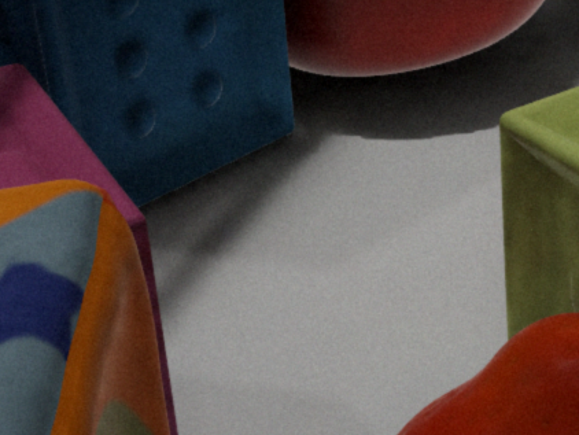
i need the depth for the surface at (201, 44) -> 332 millimeters.
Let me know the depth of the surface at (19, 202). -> 169 millimeters.
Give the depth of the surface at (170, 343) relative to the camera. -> 295 millimeters.
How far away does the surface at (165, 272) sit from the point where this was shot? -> 314 millimeters.
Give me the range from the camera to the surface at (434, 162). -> 340 millimeters.
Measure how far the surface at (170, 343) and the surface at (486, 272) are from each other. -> 55 millimeters.
